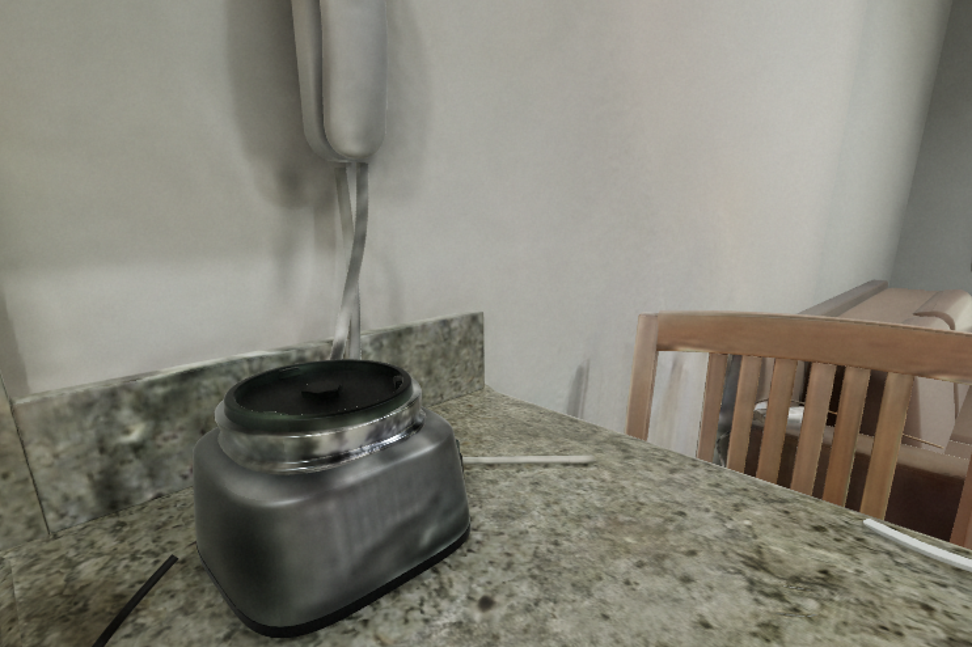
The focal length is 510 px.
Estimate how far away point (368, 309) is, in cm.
56.1
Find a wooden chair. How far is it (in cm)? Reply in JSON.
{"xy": [701, 330], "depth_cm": 79.6}
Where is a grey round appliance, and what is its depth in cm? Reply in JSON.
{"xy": [353, 504], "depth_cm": 29.3}
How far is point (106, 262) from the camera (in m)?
0.39
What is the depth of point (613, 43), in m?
0.76
